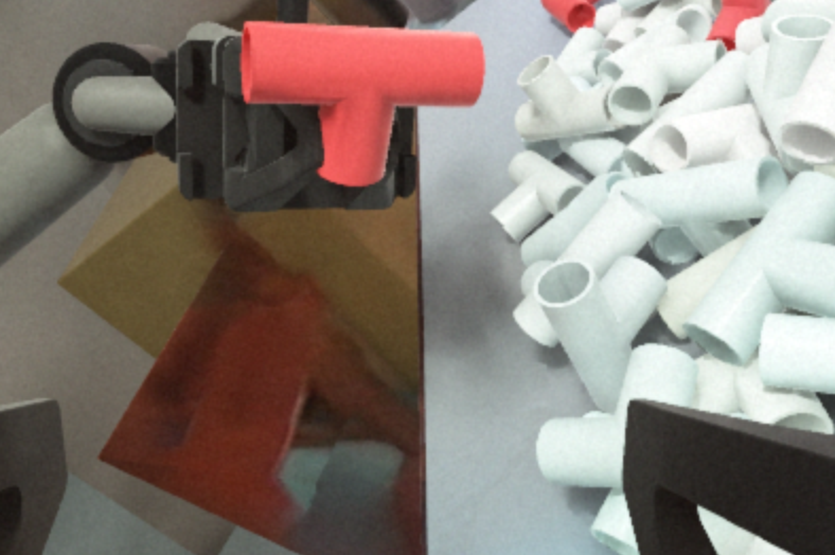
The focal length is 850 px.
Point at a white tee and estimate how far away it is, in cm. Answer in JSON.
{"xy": [730, 327], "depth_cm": 28.9}
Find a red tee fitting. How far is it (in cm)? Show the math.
Pixel: (329, 66)
Edge pixels: (356, 186), (364, 27)
Apparent span = √((364 - 356)² + (186 - 27)²) = 159 px
Actual span ≈ 5.0 cm
Depth = focal length · actual span / apparent span = 850 · 5.0 / 159 = 26.7 cm
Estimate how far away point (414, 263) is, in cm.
129.2
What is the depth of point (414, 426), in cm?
129.6
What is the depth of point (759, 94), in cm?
36.5
